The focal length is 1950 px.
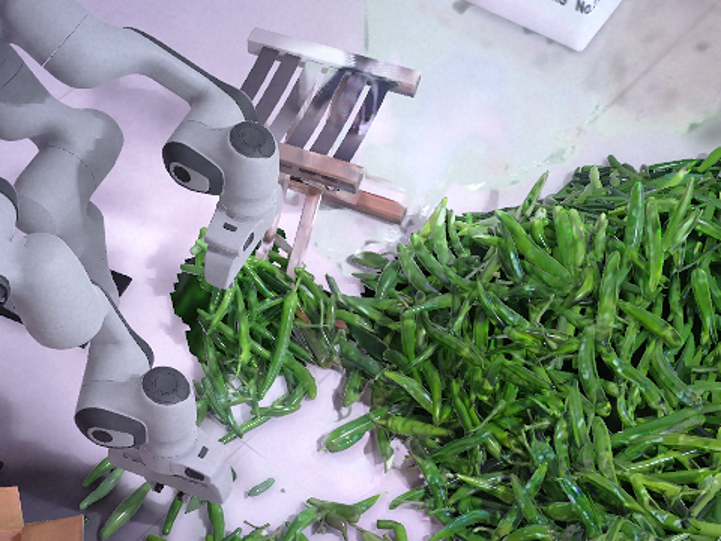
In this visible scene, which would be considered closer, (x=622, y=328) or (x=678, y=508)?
(x=678, y=508)

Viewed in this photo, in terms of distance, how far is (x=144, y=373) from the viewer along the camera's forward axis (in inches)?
113.10

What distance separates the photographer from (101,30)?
113.92 inches

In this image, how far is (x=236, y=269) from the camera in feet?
9.934

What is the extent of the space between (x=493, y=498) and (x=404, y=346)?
1.012 feet

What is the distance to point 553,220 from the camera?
3414mm

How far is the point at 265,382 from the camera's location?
3286 millimetres

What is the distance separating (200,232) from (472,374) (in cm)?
55.9

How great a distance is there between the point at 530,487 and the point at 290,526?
38.8 cm

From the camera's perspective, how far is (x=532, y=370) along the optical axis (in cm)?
321.5

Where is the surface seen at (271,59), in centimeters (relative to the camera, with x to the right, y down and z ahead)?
(-15.2, -35.8, 330.2)

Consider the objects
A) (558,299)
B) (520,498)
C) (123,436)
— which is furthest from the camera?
(558,299)

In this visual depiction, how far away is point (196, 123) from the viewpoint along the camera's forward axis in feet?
9.654

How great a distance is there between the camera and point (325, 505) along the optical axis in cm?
314.6

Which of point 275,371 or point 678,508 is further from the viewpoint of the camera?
point 275,371

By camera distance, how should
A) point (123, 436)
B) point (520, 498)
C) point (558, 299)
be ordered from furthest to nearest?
point (558, 299) > point (520, 498) > point (123, 436)

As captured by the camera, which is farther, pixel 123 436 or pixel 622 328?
pixel 622 328

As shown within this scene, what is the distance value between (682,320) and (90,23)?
1.109 m

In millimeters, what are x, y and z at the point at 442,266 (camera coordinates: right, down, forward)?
(141, -6, 3340)

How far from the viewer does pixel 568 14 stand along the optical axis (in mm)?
3821

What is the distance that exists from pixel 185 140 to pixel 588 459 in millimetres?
798

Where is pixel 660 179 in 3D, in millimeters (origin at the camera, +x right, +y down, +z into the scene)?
(553, -168, 3584)

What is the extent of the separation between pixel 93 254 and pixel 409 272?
0.555m
